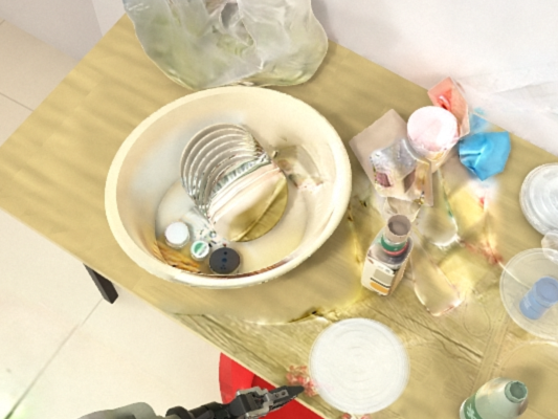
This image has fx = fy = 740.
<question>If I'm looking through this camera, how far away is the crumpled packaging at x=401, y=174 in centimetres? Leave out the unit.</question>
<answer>119</answer>
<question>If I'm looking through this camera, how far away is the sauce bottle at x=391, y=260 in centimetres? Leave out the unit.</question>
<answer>105</answer>
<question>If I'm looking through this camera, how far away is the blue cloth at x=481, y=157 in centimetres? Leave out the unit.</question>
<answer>123</answer>
